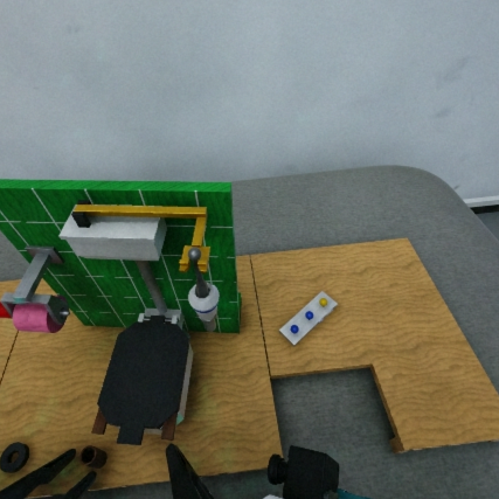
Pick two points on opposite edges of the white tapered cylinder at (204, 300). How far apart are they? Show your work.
Actual size ≈ 2.0 cm
Opposite edges: (188, 297), (217, 303)
Size in pixels = √((217 - 188)² + (303 - 297)²) = 30 px
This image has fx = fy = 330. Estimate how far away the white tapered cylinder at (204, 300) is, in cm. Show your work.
Depth = focal length · actual size / size in pixels = 330 · 2.0 / 30 = 22.0 cm
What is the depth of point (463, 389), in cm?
34.5
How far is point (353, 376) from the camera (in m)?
0.382
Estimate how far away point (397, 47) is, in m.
0.609
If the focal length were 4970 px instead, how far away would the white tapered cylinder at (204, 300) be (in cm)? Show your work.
Depth = focal length · actual size / size in pixels = 4970 · 2.0 / 30 = 331.3 cm
